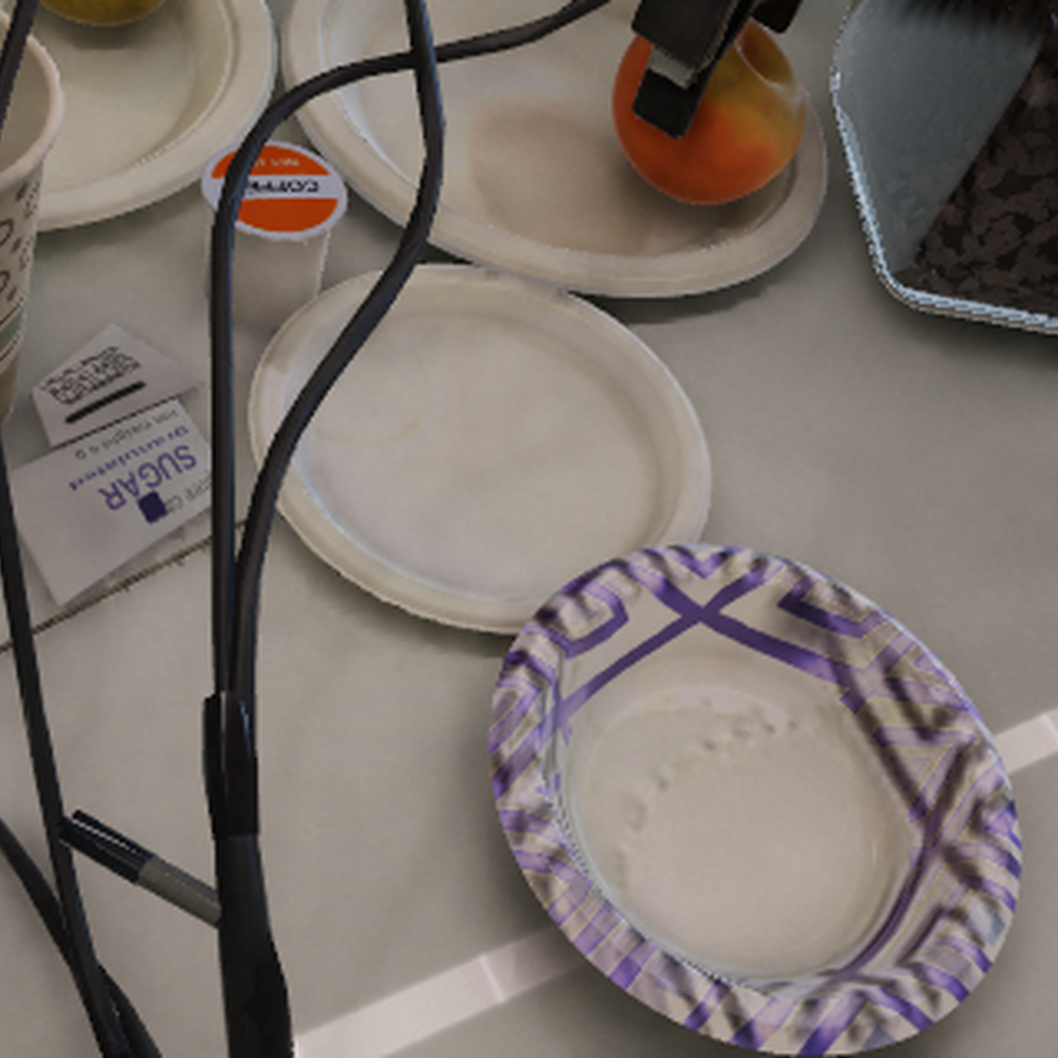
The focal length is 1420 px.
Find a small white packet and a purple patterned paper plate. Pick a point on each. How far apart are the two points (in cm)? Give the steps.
Small white packet: pixel (114, 362), depth ≈ 44.0 cm
Purple patterned paper plate: pixel (686, 702), depth ≈ 43.1 cm
Gap across the image ≈ 20.6 cm
Depth gap = 44.0 − 43.1 = 0.9 cm
Distance = √(gap across the image² + depth gap²) = √(20.6² + 0.9²) = 20.6 cm
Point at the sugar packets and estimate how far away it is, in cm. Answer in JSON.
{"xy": [61, 494], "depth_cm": 40.7}
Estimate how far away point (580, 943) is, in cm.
34.5
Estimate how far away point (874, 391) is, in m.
0.538
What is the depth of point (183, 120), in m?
0.511
